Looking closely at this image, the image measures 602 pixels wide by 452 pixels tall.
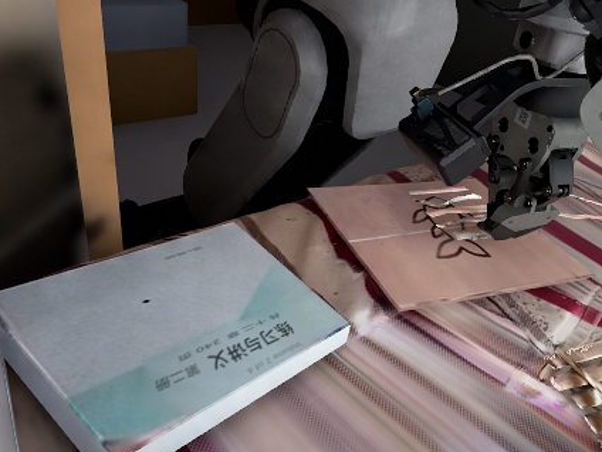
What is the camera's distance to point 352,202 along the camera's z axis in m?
0.538

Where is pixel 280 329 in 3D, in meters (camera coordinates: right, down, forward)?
(-0.013, 0.067, 0.362)

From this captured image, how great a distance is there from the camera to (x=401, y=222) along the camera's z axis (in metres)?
0.515

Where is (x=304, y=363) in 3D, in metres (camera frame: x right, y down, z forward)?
(0.003, 0.088, 0.354)

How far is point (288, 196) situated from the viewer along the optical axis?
3.596 feet

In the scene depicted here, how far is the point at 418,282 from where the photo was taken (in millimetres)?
439

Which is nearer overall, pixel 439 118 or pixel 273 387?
pixel 273 387

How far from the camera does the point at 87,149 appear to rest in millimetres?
443

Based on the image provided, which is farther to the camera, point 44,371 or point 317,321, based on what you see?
point 317,321

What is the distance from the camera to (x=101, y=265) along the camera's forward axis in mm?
393

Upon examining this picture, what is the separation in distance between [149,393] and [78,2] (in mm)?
264

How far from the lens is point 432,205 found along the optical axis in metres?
0.546

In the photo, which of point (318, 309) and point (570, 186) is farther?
point (570, 186)

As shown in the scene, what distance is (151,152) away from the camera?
222.1 cm

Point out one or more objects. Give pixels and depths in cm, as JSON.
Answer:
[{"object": "board", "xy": [396, 225], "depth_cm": 51.0}, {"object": "book", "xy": [168, 366], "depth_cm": 32.5}]

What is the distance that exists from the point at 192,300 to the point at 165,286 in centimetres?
2.3

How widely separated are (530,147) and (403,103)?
33.0cm

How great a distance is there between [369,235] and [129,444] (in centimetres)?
27.5
